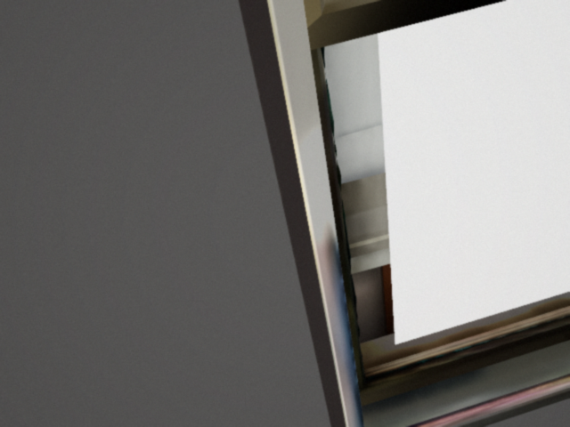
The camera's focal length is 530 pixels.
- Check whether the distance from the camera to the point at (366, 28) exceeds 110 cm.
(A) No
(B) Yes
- A
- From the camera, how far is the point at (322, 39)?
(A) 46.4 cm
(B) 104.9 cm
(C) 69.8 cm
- A
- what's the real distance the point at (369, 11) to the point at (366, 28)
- 1.4 cm.
